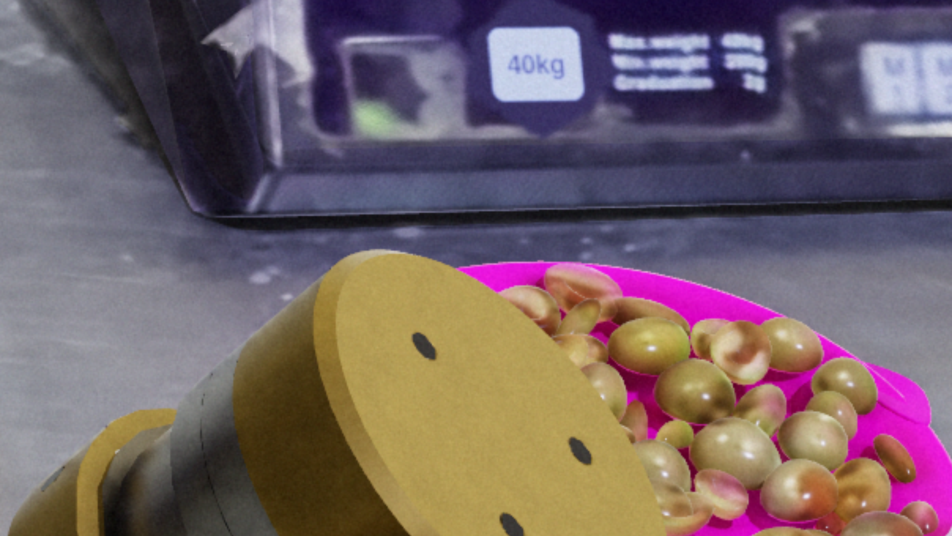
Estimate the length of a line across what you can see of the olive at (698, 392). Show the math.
Actual span ≈ 2.1 cm
Edge pixels: (657, 378), (734, 404)
Span in the image = √((734 - 657)² + (404 - 378)²) = 81 px
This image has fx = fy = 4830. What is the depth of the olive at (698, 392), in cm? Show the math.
Distance = focal length × actual span / span in the image = 4830 × 2.1 / 81 = 125.2 cm
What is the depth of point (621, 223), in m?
1.321
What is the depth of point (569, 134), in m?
1.297
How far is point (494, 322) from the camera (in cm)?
63.3
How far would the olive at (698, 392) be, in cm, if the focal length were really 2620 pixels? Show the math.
Distance = focal length × actual span / span in the image = 2620 × 2.1 / 81 = 67.9 cm
